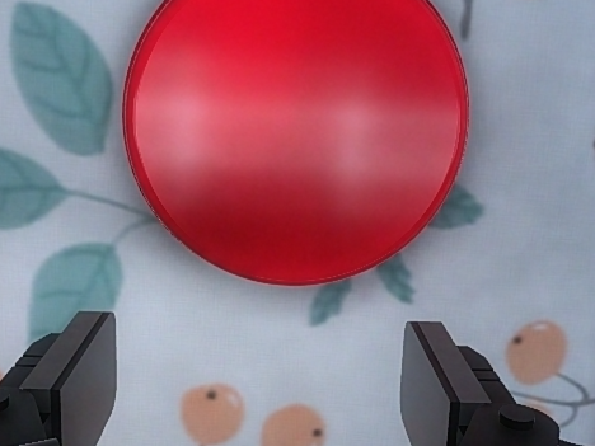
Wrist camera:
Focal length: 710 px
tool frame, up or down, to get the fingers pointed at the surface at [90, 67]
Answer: Shift up.
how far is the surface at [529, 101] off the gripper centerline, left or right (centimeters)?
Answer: 7.6 centimeters right, more or less.
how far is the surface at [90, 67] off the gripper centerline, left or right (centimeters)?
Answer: 4.9 centimeters left, more or less.
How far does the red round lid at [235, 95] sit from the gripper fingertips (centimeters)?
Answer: I estimate 7.4 centimeters.
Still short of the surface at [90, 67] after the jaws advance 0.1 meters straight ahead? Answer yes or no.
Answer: no
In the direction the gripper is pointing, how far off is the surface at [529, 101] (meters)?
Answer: Roughly 0.066 meters.
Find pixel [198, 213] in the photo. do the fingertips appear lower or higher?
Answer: The fingertips are lower in the photo.
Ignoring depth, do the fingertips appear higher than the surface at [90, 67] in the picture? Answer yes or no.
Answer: No.
